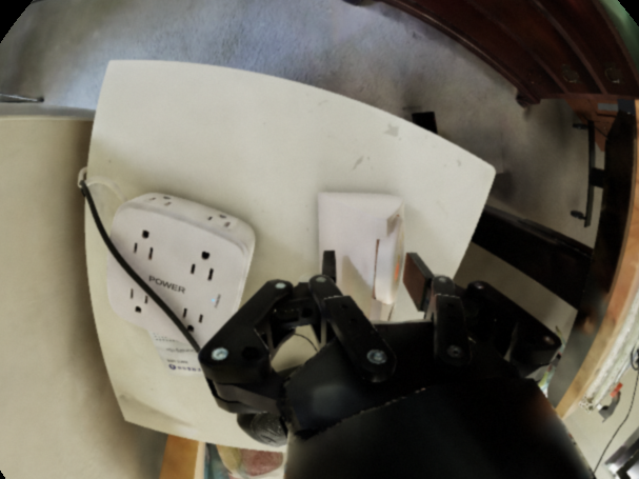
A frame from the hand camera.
How far should the hand move laterally to line up with the surface at (579, 286), in centimeters? Reply in plain English.
=> From here, 40.4 cm to the right.
what's the forward distance to the surface at (579, 286) from the fingertips along the approach axis
Answer in centimeters. Reply in plain English.
=> Approx. 11.1 cm.
Left or right of the claw is the surface at (548, 263)? Reply in plain English.
=> Right for the surface at (548, 263).
The surface at (598, 260): nearer than 90 cm to the end effector's fingertips? Yes or no?
=> yes
What distance separates the surface at (548, 263) from the camera, in centimeters? Reply in plain English.
=> 38.0 cm from the camera.
